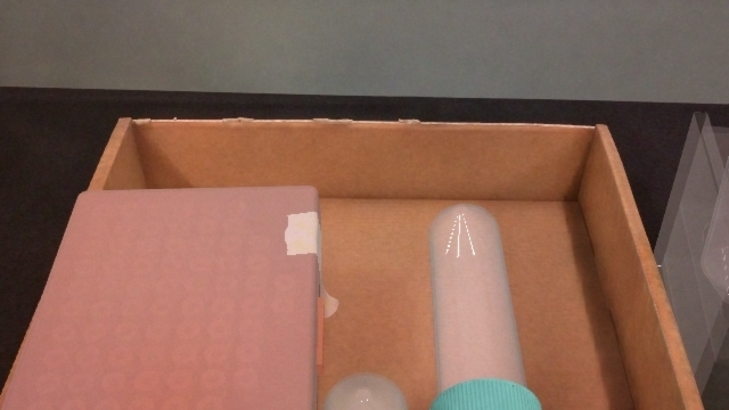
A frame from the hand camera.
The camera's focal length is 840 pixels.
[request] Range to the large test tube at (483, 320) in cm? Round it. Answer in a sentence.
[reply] I'd estimate 27 centimetres.
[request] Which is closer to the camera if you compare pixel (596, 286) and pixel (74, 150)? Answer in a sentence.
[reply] It looks like pixel (596, 286) is nearer.
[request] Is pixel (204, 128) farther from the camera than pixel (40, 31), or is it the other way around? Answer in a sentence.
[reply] That's pixel (40, 31).
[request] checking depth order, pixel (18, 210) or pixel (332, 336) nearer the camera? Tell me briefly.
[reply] Should be pixel (332, 336).
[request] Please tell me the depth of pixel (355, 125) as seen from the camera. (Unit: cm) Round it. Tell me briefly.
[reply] 35 centimetres, roughly.
